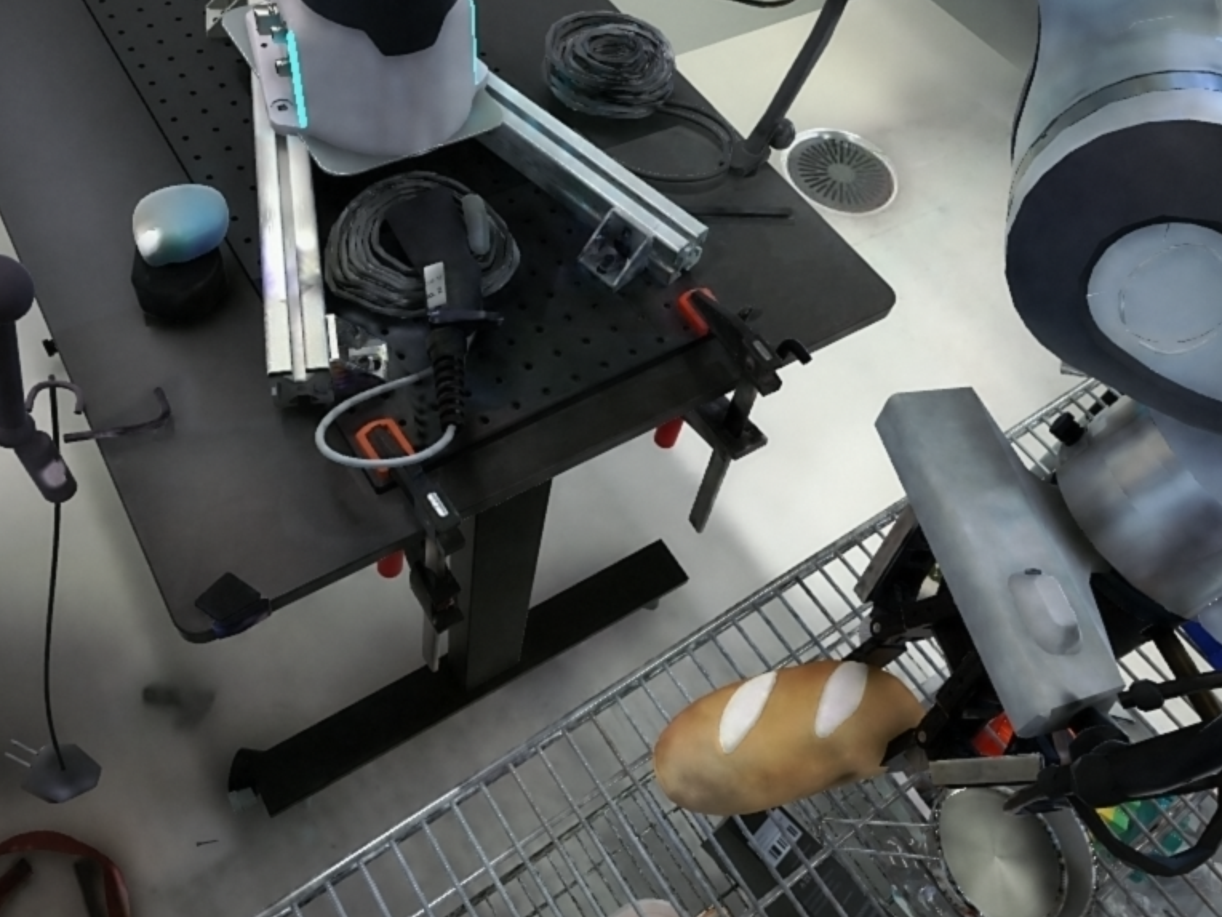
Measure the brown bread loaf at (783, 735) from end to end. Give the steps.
True size: about 13.7 cm
Opposite edges: (655, 775), (914, 695)
Apparent size = sqrt((914 - 655)^2 + (775 - 695)^2) = 271 px
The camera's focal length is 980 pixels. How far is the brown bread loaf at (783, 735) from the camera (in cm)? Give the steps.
Depth = focal length * true size / apparent size = 980 * 13.7 / 271 = 49.5 cm
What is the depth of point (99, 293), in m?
0.718
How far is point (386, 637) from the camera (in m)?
1.363
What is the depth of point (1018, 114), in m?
0.419
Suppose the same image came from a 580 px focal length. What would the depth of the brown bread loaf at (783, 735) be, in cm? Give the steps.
Depth = focal length * true size / apparent size = 580 * 13.7 / 271 = 29.3 cm
